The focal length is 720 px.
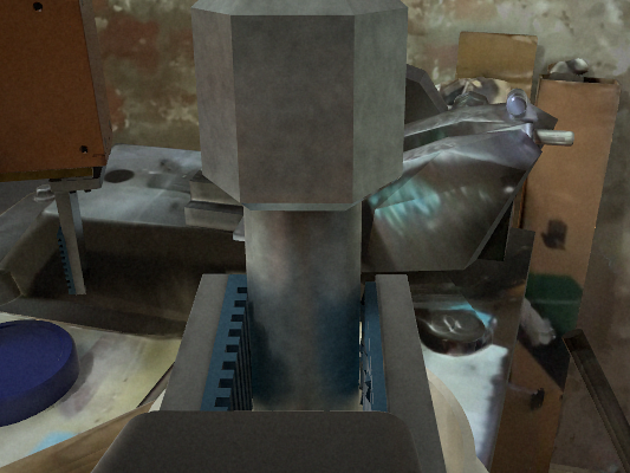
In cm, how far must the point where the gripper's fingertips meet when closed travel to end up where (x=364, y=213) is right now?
31.5

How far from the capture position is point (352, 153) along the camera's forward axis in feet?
0.357

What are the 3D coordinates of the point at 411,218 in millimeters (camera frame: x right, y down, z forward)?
(61, -11, 449)

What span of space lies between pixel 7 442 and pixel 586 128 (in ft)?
2.176

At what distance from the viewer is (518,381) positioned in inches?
37.46

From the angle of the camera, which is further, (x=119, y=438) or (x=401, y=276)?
(x=401, y=276)

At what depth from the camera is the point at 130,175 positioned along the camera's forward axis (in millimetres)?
551

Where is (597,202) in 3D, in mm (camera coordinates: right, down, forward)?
(330, -39, 834)

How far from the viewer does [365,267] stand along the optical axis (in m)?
0.472

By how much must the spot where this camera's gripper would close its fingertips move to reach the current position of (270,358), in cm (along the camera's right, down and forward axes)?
(-0.6, 0.5, -1.1)

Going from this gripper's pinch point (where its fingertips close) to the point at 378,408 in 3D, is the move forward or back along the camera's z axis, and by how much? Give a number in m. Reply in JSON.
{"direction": "back", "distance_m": 0.034}

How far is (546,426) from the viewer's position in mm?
969

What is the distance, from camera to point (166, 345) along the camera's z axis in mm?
480

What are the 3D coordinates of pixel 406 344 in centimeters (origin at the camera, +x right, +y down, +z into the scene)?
(1.5, 1.8, 11.8)

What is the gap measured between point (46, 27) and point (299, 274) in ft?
0.915

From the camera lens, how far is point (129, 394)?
44.0cm

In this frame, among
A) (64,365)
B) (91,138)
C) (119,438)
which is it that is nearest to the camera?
(119,438)

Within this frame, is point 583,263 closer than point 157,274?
No

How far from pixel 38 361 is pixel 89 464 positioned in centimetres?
11.5

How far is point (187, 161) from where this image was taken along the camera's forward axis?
1.870 ft

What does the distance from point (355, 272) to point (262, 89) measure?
0.126 ft

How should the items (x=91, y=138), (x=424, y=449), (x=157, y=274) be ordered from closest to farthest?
(x=424, y=449) → (x=91, y=138) → (x=157, y=274)

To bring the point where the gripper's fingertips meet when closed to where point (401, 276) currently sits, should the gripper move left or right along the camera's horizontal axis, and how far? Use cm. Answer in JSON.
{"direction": "right", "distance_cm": 1.8}

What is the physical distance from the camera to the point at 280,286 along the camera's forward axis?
123 mm

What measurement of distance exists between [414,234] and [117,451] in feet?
1.355

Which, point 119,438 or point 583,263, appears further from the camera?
point 583,263
